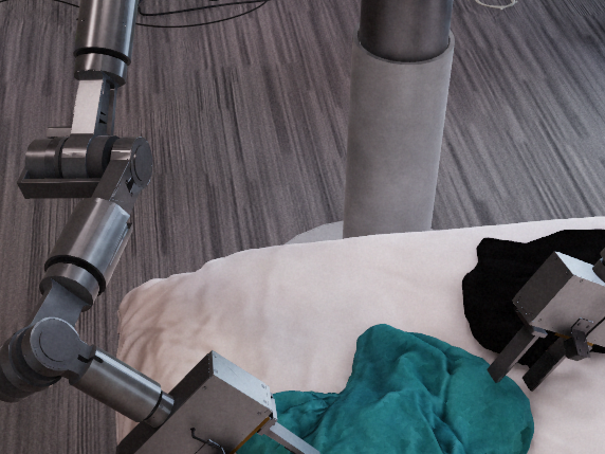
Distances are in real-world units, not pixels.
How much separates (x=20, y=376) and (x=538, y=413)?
0.644m

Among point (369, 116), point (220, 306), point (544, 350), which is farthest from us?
point (369, 116)

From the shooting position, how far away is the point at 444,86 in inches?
61.31

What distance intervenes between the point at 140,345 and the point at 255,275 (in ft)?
0.635

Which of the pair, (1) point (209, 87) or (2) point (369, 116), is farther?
(1) point (209, 87)

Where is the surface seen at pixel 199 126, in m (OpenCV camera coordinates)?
(-0.292, -0.285, 2.857)

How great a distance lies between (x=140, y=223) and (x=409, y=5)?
1286mm

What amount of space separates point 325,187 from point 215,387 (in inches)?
64.42

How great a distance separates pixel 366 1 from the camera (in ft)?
4.845

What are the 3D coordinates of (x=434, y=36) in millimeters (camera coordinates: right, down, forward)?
(196, -284, 1482)

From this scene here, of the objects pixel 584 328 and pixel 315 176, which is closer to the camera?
pixel 584 328

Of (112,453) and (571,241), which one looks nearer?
(571,241)

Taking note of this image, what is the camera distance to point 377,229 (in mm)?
1717

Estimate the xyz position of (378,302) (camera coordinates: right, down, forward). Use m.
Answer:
(0.110, 0.109, 1.450)

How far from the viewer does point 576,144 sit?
9.230 ft

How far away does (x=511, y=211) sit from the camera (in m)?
2.596

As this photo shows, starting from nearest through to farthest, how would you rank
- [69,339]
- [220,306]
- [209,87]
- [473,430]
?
1. [69,339]
2. [473,430]
3. [220,306]
4. [209,87]

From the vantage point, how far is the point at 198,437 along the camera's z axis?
3.553ft

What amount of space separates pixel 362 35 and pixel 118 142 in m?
0.464

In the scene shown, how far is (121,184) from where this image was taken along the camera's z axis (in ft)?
3.945

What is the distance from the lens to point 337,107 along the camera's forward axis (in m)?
2.934

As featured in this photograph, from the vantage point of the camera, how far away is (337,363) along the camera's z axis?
1.375 metres

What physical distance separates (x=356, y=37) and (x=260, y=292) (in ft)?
1.387
